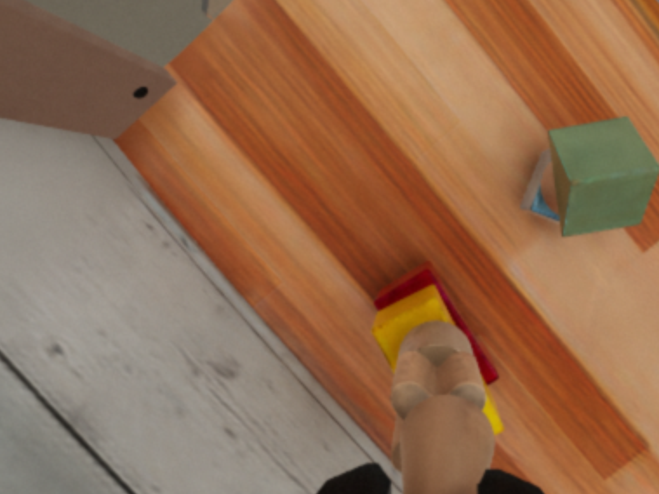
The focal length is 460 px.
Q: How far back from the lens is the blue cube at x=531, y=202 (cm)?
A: 19.0 cm
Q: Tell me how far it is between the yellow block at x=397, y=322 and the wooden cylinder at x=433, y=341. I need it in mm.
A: 30 mm
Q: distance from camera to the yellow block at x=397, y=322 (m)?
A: 0.175 m
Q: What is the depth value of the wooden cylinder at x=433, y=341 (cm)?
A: 14.6 cm
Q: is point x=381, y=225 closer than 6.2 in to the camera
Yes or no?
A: no
